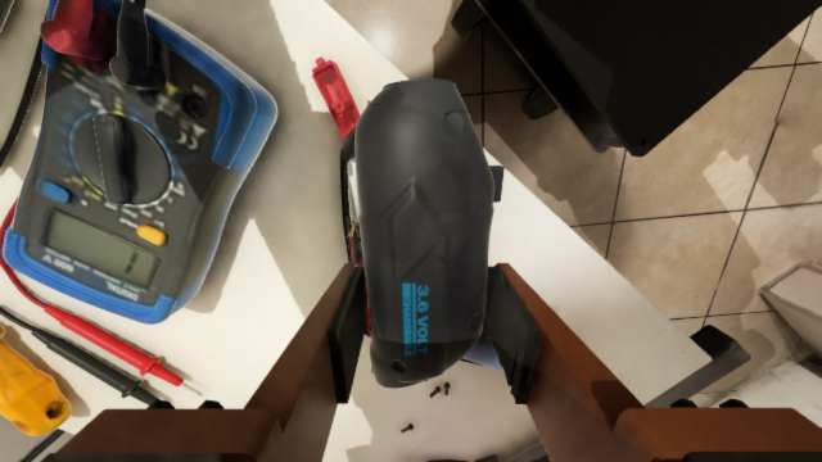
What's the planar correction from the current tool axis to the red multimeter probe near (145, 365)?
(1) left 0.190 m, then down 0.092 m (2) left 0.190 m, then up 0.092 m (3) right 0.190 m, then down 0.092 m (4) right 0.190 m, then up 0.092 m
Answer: (1) left 0.190 m, then down 0.092 m
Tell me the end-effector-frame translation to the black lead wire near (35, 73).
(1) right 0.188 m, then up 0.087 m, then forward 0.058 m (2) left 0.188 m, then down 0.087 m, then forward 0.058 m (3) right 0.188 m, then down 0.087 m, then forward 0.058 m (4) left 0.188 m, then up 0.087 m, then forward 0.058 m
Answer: (4) left 0.188 m, then up 0.087 m, then forward 0.058 m
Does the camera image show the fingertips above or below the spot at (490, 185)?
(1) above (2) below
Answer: (2) below
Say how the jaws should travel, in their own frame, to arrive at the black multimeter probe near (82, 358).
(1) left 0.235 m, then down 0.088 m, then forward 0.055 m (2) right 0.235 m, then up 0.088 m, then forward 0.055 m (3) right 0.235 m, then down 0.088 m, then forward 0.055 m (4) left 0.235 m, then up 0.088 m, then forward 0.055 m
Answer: (1) left 0.235 m, then down 0.088 m, then forward 0.055 m
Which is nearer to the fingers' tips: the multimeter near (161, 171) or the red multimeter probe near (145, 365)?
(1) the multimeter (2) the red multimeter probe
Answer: (1) the multimeter
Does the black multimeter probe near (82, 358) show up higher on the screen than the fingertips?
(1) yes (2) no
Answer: (2) no
